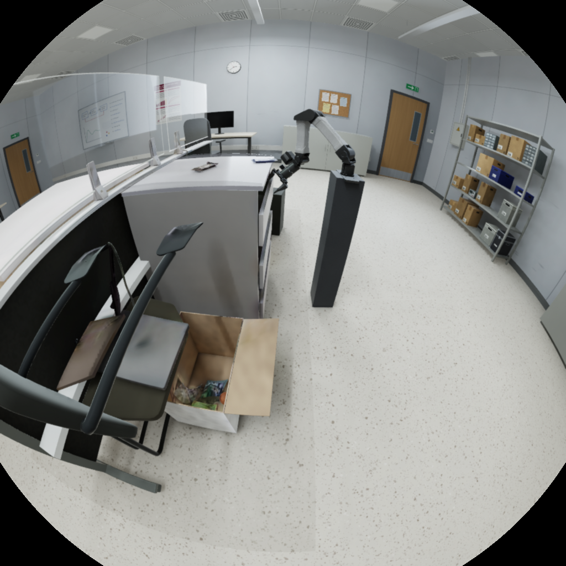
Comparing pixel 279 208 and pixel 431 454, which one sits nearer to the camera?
pixel 431 454

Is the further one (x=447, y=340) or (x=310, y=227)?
(x=310, y=227)

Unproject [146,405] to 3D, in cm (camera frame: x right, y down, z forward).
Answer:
(-41.3, 37.2, 54.6)

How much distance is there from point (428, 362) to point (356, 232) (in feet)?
5.192

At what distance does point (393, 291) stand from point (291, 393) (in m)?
1.156

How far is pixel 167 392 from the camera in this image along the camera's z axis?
0.605 metres

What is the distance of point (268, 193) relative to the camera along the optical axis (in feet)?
3.418

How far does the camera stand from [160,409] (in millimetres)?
551

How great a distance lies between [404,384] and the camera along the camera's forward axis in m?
1.103

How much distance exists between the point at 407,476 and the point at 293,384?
30.79 inches

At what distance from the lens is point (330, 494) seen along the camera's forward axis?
2.251ft

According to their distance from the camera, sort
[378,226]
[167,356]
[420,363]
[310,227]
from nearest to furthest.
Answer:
[167,356] → [420,363] → [310,227] → [378,226]

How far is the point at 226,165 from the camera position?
1.032 metres

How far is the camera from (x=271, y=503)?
2.139 ft

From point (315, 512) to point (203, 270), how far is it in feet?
3.989

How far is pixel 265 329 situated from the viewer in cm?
89.9

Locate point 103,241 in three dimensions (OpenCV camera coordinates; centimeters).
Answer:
(-73.8, -17.2, 74.0)

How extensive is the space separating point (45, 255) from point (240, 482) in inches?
44.42

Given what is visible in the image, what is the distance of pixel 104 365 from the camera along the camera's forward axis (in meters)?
0.598

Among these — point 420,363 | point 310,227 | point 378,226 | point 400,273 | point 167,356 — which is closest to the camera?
point 167,356

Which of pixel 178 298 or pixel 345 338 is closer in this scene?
pixel 178 298

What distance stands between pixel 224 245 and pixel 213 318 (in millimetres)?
317

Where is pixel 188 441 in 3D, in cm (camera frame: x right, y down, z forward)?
(-43.7, 73.4, 83.3)
